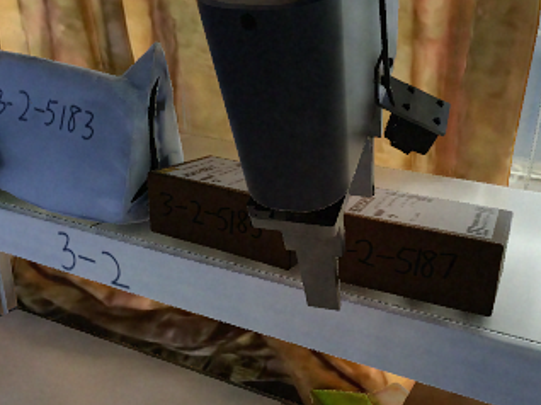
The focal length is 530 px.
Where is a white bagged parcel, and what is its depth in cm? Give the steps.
Location: (85, 171)
Edges: (76, 66), (81, 219)
Size in pixels = √((81 − 76)² + (219 − 66)²) = 153 px
Physical size ≈ 13.7 cm
Distance from the camera = focal length × physical size ÷ size in pixels = 530 × 13.7 ÷ 153 = 47.5 cm
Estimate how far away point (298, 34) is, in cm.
16.0
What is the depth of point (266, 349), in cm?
102.8
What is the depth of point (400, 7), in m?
0.714
